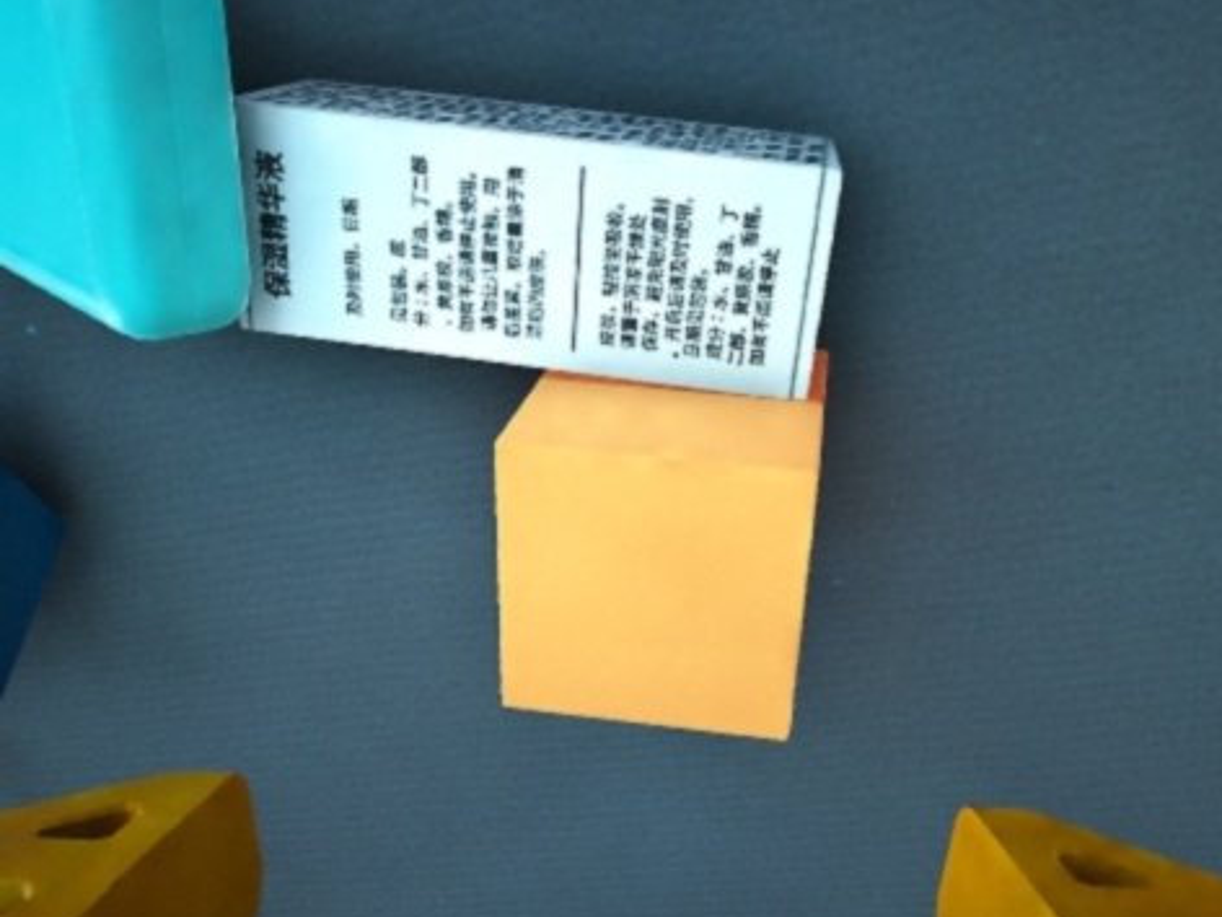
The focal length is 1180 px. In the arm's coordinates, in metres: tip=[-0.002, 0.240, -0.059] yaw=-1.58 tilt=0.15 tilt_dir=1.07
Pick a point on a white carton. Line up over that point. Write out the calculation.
White carton: pixel (436, 244)
Spot straight below the gripper: (655, 624)
Gap right in the picture: about -0.028 m
Gap up in the picture: about 0.034 m
Picture right, in the arm's axes = (cos(yaw), sin(yaw)) = (cos(-1.58), sin(-1.58)) = (-0.009, -1.000)
Picture up, in the arm's axes = (-sin(yaw), cos(yaw)) = (1.000, -0.009)
Move = gap right * picture right + gap up * picture up = -0.028 * (-0.009, -1.000) + 0.034 * (1.000, -0.009) = (0.034, 0.028) m
Goal = tip + move = (-0.002, 0.240) + (0.034, 0.028) = (0.032, 0.268) m
Length of the move = sqrt(0.034^2 + 0.028^2) = 0.044 m
Already lined up (within 0.02 m)? 0.044 >= 0.02, so no
